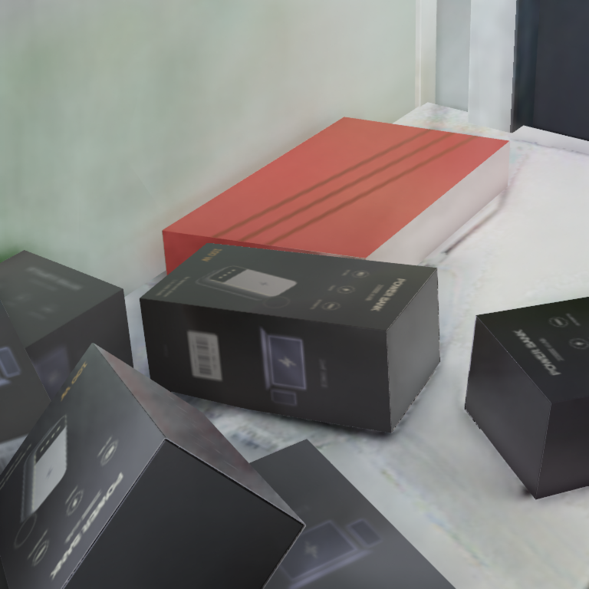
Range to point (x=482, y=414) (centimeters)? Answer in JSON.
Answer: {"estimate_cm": 83.6}
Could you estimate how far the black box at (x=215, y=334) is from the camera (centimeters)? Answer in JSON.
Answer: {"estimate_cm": 85.7}
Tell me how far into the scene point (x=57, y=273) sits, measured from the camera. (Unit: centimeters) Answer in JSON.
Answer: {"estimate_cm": 89.3}
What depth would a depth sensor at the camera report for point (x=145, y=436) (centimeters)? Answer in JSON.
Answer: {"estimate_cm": 53.4}
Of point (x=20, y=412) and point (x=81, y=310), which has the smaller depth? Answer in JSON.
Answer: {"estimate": "point (x=20, y=412)"}
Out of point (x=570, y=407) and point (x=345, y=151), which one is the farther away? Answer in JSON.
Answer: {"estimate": "point (x=345, y=151)"}
